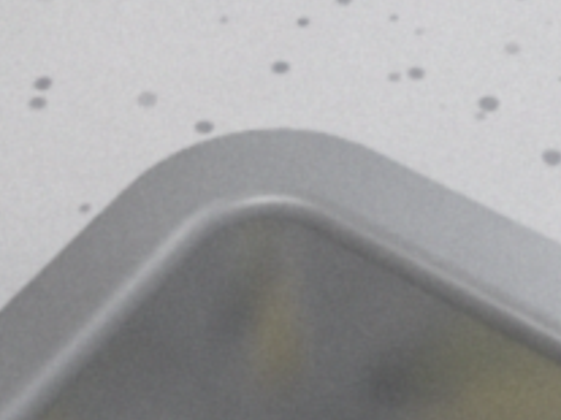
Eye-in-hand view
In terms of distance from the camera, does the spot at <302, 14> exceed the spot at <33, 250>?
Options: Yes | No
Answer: Yes
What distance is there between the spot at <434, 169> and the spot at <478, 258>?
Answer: 1.9 cm
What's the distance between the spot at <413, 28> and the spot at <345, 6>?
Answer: 1.3 cm
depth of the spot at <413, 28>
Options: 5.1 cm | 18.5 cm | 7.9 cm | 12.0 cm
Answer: 18.5 cm
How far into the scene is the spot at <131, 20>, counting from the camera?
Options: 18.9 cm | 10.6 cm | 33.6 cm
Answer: 18.9 cm
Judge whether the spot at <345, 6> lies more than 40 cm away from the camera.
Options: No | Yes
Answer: No
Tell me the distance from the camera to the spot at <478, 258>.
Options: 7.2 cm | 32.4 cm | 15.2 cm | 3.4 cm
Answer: 15.2 cm
